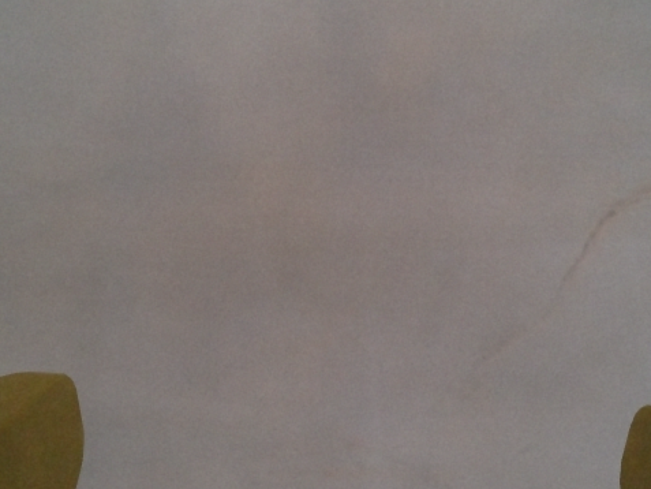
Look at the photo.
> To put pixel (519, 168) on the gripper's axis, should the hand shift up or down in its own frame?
Down.
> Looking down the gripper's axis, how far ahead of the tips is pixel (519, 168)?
12.7 centimetres.
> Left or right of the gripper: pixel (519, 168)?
Right.
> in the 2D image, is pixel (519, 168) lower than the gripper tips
No.
